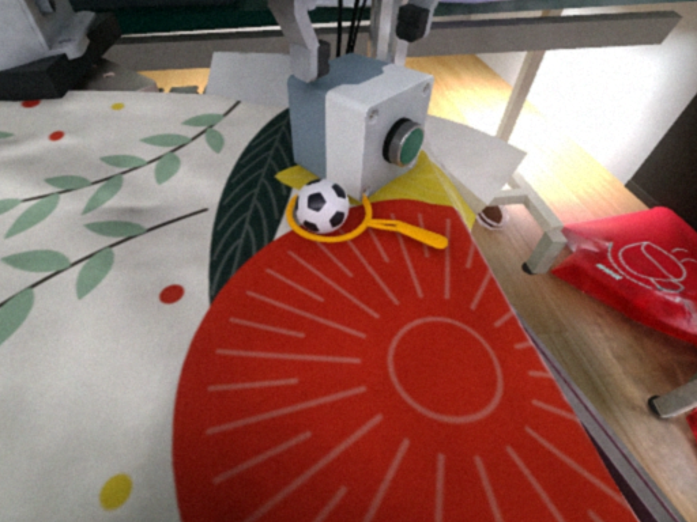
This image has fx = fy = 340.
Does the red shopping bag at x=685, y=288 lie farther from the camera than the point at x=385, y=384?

Yes

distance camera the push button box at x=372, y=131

Roughly 21.2 cm

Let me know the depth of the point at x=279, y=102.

Roughly 34.9 cm

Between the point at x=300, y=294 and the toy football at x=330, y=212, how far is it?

Roughly 5.2 cm

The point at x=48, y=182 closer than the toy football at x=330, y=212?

No

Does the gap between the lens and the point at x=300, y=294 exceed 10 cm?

Yes

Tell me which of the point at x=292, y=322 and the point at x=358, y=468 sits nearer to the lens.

The point at x=358, y=468

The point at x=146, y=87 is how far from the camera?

Roughly 35.0 cm

